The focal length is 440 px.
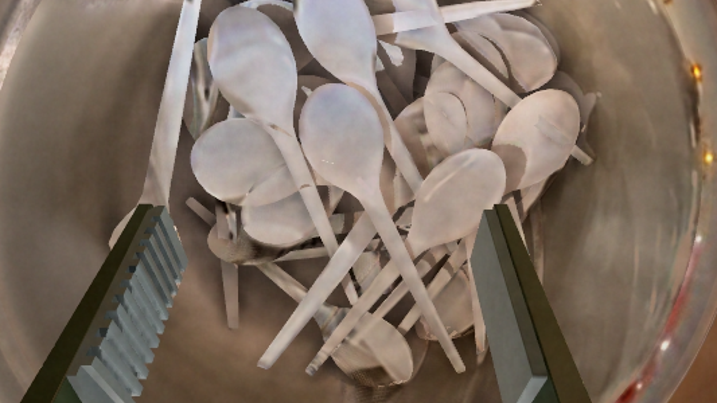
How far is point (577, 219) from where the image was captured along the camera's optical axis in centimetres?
24.4

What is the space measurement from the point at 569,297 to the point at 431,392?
92 mm

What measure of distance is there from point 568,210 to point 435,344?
0.113 meters

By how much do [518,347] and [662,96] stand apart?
0.519 feet

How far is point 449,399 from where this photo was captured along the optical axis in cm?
24.2

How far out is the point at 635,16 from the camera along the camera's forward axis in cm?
18.1

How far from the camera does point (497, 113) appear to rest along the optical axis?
9.10 inches

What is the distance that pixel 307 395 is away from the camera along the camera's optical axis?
0.818ft

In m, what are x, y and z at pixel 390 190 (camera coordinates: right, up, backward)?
(0.017, 0.006, -0.230)

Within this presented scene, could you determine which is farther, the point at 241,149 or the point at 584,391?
the point at 241,149

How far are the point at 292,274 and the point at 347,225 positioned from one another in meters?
0.060

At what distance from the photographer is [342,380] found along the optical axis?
262 mm

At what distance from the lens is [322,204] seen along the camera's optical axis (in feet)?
0.742

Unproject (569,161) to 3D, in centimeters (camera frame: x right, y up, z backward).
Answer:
(11.9, 2.2, -24.7)

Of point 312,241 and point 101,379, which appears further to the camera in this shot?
point 312,241

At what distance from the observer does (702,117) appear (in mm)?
179

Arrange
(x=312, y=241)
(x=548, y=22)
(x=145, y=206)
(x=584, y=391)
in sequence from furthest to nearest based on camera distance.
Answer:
(x=312, y=241)
(x=548, y=22)
(x=145, y=206)
(x=584, y=391)
